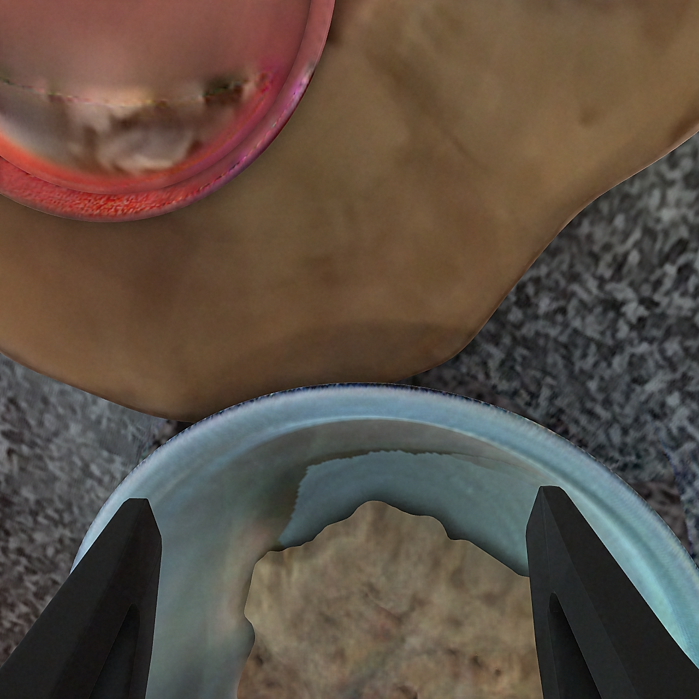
### Which of these is closer to the viewer: the point at [108, 588] or the point at [451, 355]? Answer in JSON.
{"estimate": "point at [108, 588]"}

### Taking the point at [248, 79] as the closer one, how much farther is the point at [670, 478] (centimetres)? Answer in JSON.
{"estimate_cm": 10.5}

### I want to know how far the point at [158, 87] is from the camera. Report lengths in centimetres. Answer in JSON.
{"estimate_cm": 26.6}

### If I drew a straight line from the point at [451, 355] to the point at [641, 490], how long would it be (centimetres)? Answer in JSON.
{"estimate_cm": 14.8}

### Looking at this photo, what's the depth of the point at [641, 490] (centimetres)? Answer in JSON.
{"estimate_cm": 37.1}

### Camera distance of the point at [269, 455] (centimetres)? Answer in JSON.
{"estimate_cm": 35.5}

### what is distance between the point at [248, 79] and the point at [158, 87]
Report lengths in centimetres. Answer in JSON.
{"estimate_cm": 3.3}

